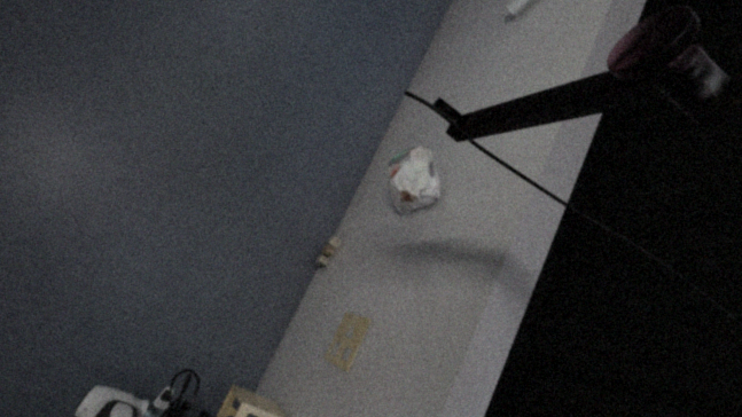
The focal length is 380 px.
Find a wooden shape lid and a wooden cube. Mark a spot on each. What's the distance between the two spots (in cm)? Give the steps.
Wooden shape lid: at (364, 322), depth ≈ 90.8 cm
Wooden cube: at (267, 411), depth ≈ 95.0 cm
Offset across the image ≈ 32.9 cm
Depth offset = 95.0 - 90.8 = 4.2 cm
Distance = sqrt(offset across the image^2 + depth offset^2) = sqrt(32.9^2 + 4.2^2) = 33.2 cm
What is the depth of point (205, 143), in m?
1.189
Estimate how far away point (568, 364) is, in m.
1.523
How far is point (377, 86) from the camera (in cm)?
142.4
